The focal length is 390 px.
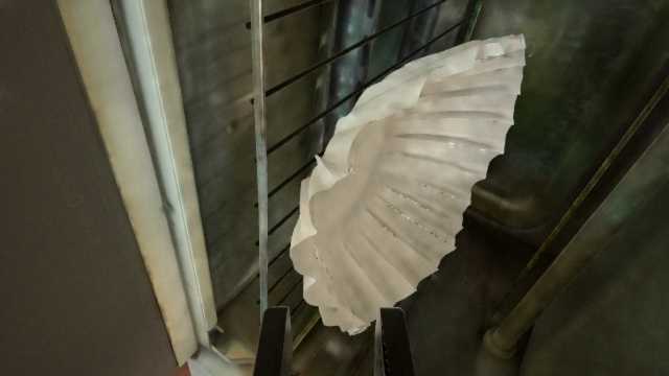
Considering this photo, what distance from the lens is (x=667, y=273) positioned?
134 mm

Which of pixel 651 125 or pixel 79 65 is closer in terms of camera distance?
pixel 79 65

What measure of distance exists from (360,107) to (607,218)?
116 millimetres

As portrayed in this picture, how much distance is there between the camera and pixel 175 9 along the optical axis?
124 mm

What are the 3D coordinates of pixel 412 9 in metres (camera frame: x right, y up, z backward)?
(0.054, 0.124, -0.272)

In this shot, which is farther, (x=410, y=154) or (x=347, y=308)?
(x=410, y=154)

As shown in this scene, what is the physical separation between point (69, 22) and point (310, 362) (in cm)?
20.0

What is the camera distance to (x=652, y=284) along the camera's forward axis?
140mm

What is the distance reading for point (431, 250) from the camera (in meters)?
0.24

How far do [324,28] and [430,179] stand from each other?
10.5 centimetres

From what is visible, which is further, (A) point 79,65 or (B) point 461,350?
(B) point 461,350

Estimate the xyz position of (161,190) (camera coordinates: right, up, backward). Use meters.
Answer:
(-0.067, -0.001, -0.151)

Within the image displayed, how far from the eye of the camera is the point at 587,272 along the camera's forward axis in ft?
0.71

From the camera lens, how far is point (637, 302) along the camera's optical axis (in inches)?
5.66

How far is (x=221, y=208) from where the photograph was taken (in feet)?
0.64

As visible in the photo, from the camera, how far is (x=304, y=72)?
121 mm

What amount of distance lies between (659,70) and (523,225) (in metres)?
0.14
